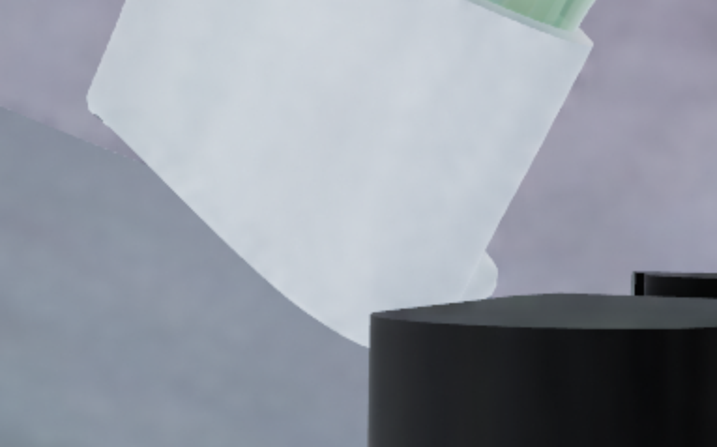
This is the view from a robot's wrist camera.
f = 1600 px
Question: Is the spot at pixel (375, 302) more distant from the camera than 0.3 metres? (yes/no)
Answer: No

Question: How far is the spot at pixel (313, 126) from me, looking through this camera?
Answer: 0.136 metres

Question: Work out how far the spot at pixel (223, 391) is from the camera's viewpoint.
Answer: 0.260 metres

